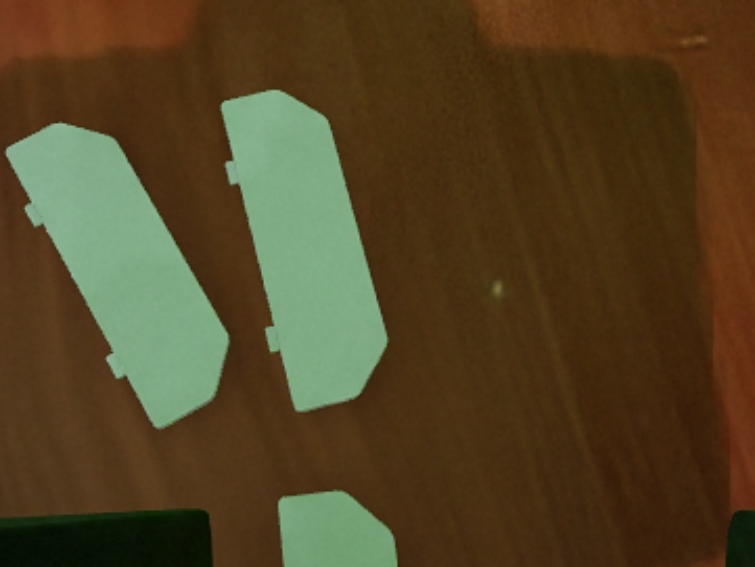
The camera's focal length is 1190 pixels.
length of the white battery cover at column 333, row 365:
5.2 centimeters
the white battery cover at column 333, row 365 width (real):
1.6 centimeters
